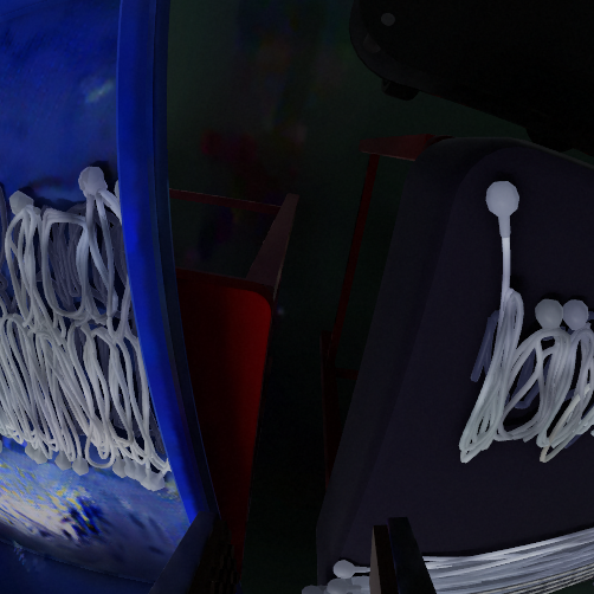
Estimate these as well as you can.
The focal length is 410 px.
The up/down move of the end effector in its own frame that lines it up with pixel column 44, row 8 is 22.0 centimeters up.
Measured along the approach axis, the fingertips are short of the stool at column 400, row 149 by 30.5 centimeters.
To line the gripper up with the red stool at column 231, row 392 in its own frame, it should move 6.5 centimeters to the left and 4.1 centimeters down.
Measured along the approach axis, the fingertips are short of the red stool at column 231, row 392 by 19.1 centimeters.
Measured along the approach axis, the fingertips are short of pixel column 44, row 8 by 12.6 centimeters.
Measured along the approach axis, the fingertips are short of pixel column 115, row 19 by 13.3 centimeters.
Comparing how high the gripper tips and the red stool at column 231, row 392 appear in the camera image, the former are lower.
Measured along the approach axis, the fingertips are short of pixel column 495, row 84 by 27.2 centimeters.
